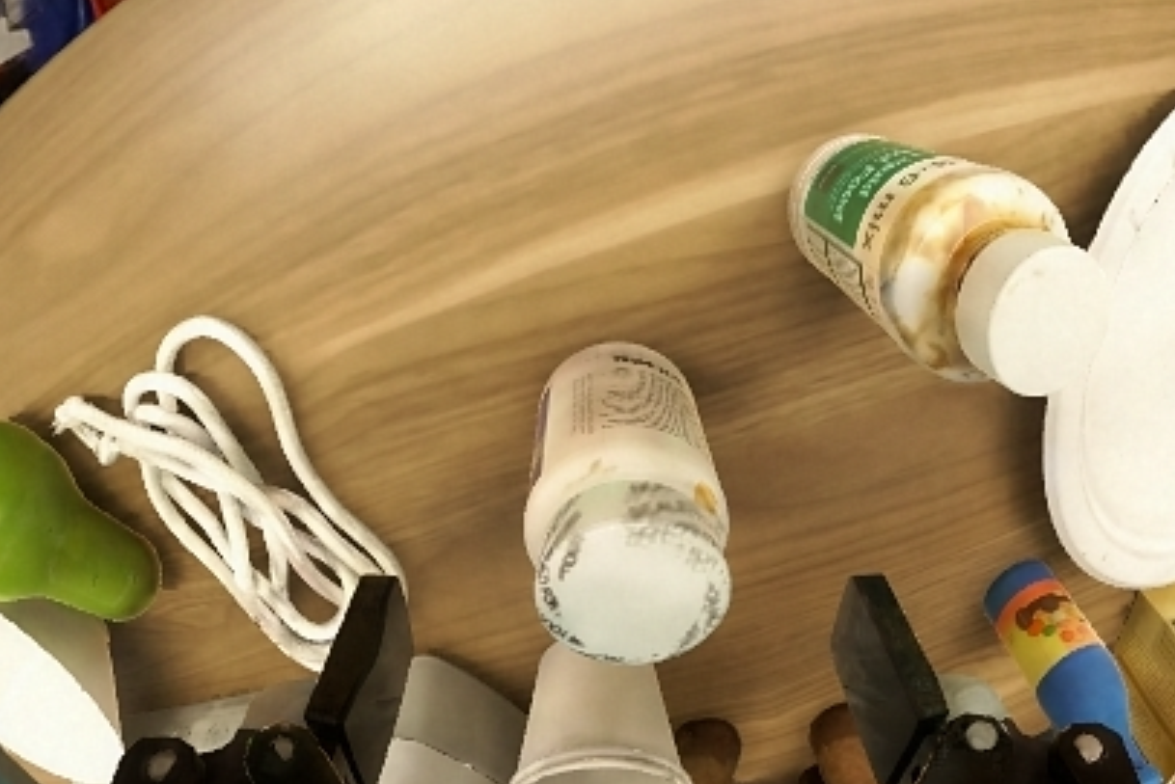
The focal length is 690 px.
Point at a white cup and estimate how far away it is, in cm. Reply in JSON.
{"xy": [612, 742], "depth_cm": 19.7}
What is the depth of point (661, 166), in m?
0.175
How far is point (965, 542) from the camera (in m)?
0.235
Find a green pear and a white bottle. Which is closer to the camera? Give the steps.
Green pear: at (15, 513), depth ≈ 17.3 cm
White bottle: at (620, 438), depth ≈ 14.5 cm
Compare the depths: 14.5 < 17.3
Closer to the camera: white bottle
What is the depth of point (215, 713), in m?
0.256
